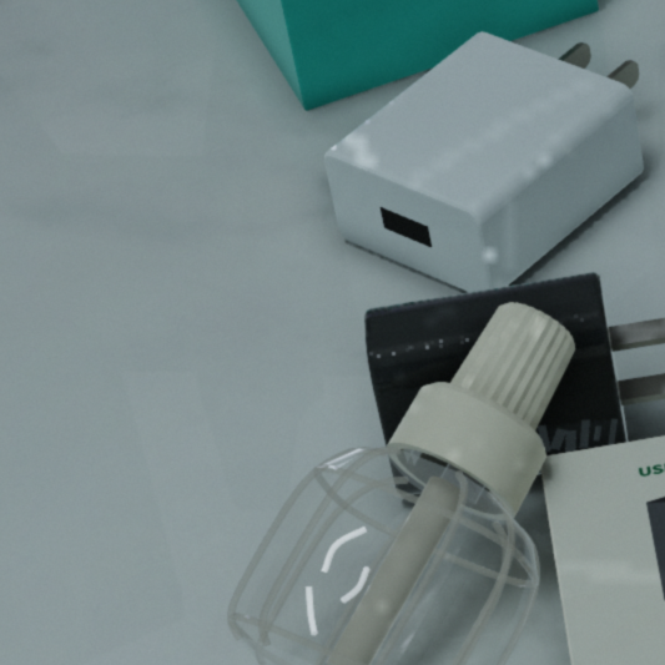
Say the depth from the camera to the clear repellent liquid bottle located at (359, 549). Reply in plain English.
Depth: 0.646 m.
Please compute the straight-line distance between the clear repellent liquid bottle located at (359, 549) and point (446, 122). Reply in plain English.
About 0.133 m apart.
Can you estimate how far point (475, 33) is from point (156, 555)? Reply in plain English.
I get 0.159 m.
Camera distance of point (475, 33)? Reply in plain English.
0.806 m.
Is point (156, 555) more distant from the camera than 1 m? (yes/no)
no
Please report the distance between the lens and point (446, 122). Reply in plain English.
The camera is 0.752 m from point (446, 122).
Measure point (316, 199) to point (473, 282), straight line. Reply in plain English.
I get 0.051 m.
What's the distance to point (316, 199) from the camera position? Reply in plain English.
0.779 m, roughly.
